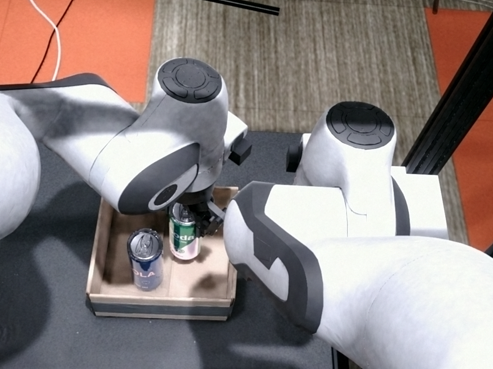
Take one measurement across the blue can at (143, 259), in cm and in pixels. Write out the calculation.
True size: about 5.1 cm
Edge pixels: (128, 260), (163, 258)
Size in the image = sqrt((163 - 128)^2 + (260 - 258)^2) = 35 px
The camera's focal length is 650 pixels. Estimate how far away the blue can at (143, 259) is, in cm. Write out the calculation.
Depth = focal length * true size / size in the image = 650 * 5.1 / 35 = 94.7 cm
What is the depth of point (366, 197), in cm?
62.5
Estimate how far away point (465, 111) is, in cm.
104.6
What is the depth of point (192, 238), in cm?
97.6
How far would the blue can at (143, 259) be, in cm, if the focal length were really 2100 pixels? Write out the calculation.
Depth = focal length * true size / size in the image = 2100 * 5.1 / 35 = 306.0 cm
